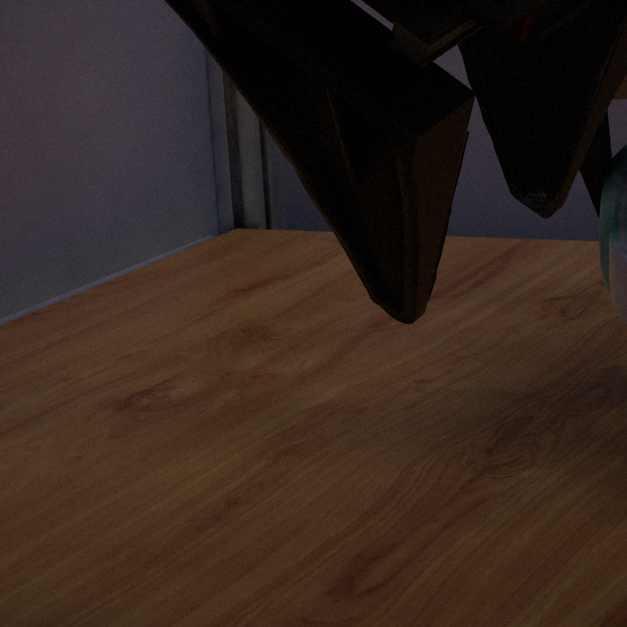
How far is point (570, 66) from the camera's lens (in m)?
0.473

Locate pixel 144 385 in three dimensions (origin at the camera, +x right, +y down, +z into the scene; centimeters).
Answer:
(-7.7, 3.3, 96.6)

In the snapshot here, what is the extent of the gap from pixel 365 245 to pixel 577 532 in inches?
11.26

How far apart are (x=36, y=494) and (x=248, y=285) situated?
362mm

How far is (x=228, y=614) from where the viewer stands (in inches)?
26.76

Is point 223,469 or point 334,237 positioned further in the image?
point 334,237

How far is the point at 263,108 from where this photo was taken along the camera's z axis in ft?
1.506

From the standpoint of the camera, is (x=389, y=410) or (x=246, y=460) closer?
(x=246, y=460)

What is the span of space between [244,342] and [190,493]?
0.769ft

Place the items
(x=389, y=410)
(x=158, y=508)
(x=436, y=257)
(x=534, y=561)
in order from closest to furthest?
(x=436, y=257) < (x=534, y=561) < (x=158, y=508) < (x=389, y=410)

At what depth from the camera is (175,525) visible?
77.0cm

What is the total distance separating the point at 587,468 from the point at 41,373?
1.001 ft

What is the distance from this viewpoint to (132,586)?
71.1cm

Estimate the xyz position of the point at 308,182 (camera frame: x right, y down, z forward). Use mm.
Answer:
(-1, -29, 468)

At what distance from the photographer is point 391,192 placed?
17.96 inches

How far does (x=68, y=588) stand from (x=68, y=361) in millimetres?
315

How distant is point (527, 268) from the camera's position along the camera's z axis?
3.802 ft

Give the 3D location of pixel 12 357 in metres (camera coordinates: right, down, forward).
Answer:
(-0.147, 0.022, 1.034)

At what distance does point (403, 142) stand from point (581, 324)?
0.627m

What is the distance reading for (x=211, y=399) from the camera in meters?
0.935

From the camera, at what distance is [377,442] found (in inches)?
33.67

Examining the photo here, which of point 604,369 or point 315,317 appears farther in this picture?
point 315,317

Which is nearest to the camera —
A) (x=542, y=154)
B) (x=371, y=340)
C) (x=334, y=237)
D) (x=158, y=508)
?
(x=542, y=154)
